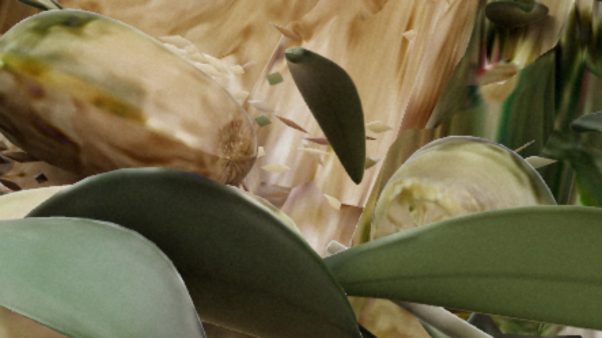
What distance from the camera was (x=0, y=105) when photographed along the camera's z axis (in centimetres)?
58.2

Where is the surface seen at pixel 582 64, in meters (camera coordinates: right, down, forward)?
(0.061, -0.023, 0.544)

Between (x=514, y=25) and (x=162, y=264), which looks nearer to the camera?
(x=162, y=264)

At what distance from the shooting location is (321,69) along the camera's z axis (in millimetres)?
495

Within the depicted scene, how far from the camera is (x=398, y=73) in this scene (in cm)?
59.4

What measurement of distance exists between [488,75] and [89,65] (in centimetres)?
9.1

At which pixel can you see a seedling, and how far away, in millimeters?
(228, 251), 369 millimeters

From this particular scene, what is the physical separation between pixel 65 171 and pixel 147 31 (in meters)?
0.06

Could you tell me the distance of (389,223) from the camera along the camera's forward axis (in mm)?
514

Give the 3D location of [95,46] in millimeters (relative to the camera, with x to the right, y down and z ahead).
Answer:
(-47, -28, 576)

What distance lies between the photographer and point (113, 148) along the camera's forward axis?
571mm

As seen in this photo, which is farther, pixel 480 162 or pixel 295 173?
pixel 295 173

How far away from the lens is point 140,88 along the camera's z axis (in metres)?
0.57

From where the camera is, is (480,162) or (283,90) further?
(283,90)

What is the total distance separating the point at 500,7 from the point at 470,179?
0.05 metres

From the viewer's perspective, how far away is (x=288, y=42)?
61.4 centimetres

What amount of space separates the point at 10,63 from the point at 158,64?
1.34 inches

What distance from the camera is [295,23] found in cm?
61.6
